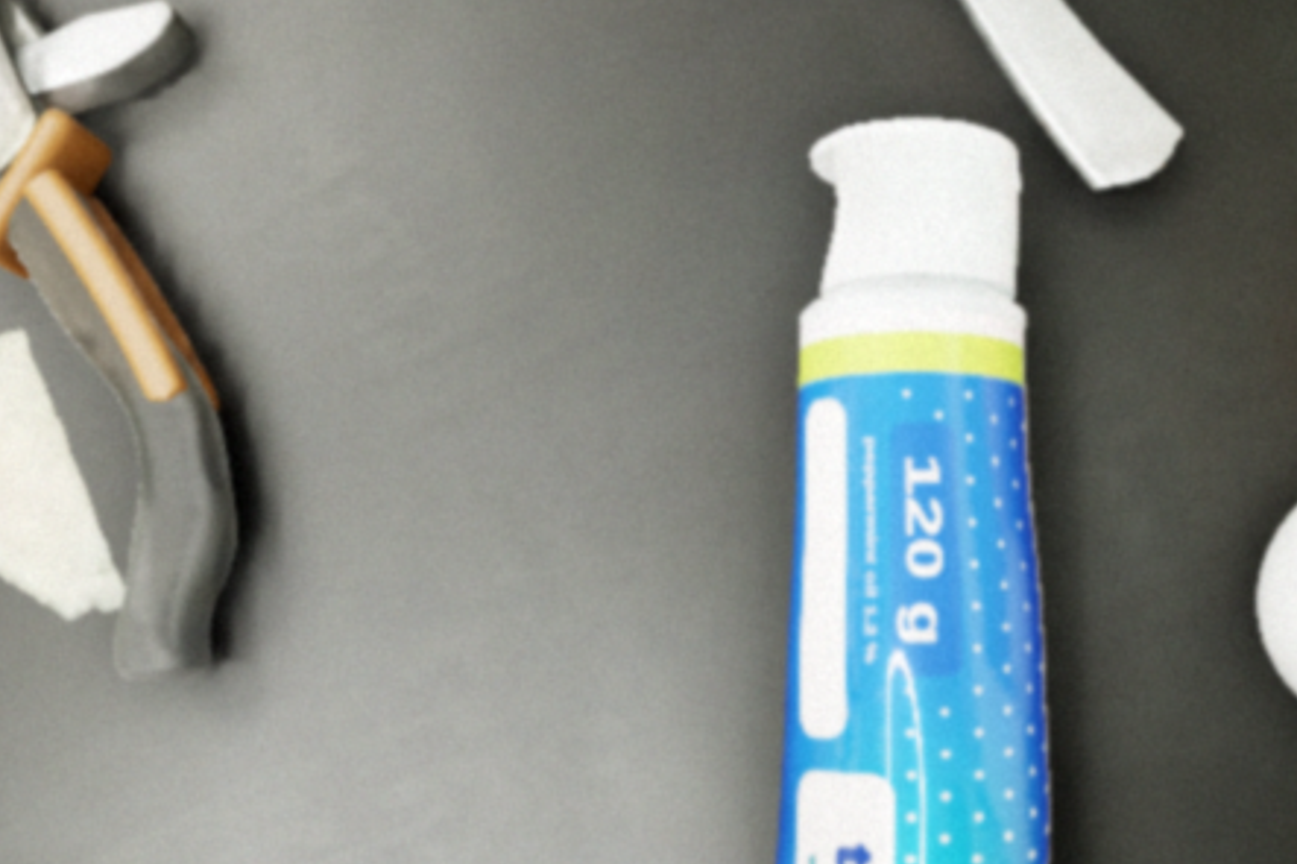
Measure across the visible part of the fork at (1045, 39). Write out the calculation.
Physical size: about 1.4 cm
Opposite edges: (1007, 73), (1074, 16)
Apparent size = sqrt((1074 - 1007)^2 + (73 - 16)^2) = 88 px
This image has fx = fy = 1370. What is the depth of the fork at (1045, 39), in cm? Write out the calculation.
Depth = focal length * physical size / apparent size = 1370 * 1.4 / 88 = 21.8 cm
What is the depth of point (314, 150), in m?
0.223
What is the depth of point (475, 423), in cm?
22.1
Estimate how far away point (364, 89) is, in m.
0.224
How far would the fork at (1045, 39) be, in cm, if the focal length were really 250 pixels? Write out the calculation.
Depth = focal length * physical size / apparent size = 250 * 1.4 / 88 = 4.0 cm
